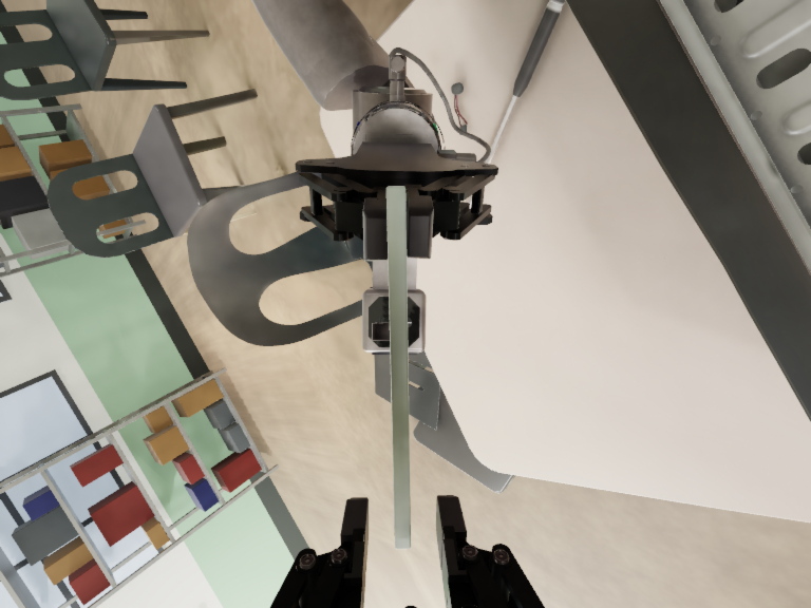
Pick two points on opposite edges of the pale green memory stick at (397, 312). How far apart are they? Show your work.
Physical span ~ 12.8 cm
Opposite edges: (396, 185), (401, 548)
Span in pixels = sqrt((401 - 396)**2 + (548 - 185)**2) = 363 px
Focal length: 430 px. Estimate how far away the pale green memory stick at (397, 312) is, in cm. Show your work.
Depth = focal length * physical span / span in pixels = 430 * 12.8 / 363 = 15.2 cm
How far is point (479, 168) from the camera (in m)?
0.190
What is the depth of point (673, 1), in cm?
18.1
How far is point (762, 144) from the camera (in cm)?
18.3
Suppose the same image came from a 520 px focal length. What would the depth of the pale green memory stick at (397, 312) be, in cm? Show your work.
Depth = focal length * physical span / span in pixels = 520 * 12.8 / 363 = 18.3 cm
